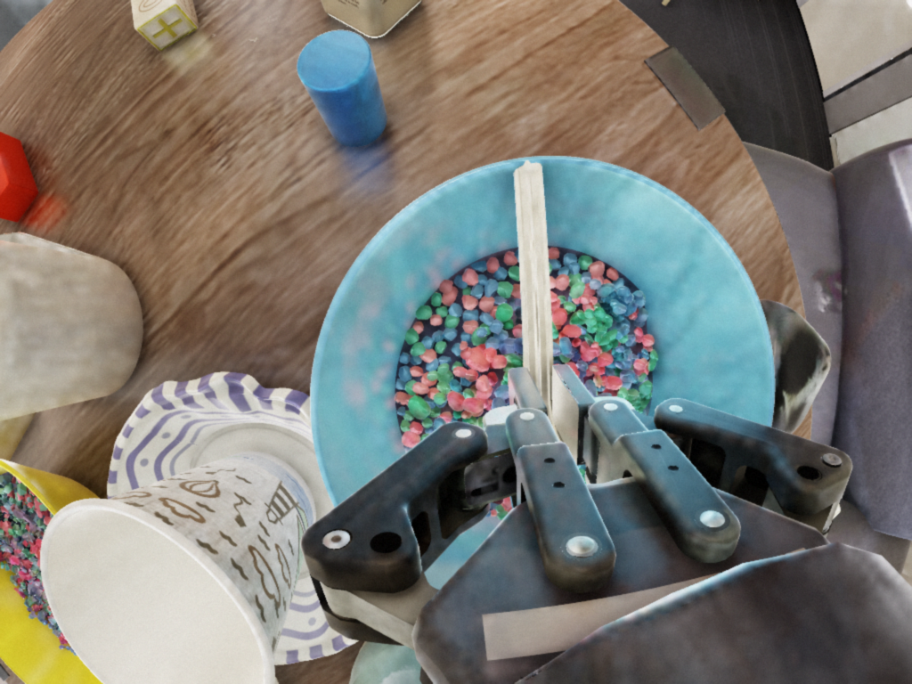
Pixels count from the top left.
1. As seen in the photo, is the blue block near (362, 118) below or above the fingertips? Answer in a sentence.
In the photo, the blue block near (362, 118) is above the fingertips.
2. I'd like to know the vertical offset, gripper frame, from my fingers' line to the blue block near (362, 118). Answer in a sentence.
Move 10.5 centimetres up.
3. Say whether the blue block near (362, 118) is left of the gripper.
yep
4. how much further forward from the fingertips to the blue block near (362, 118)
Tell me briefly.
4.8 centimetres ahead.
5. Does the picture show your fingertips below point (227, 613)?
Nope.
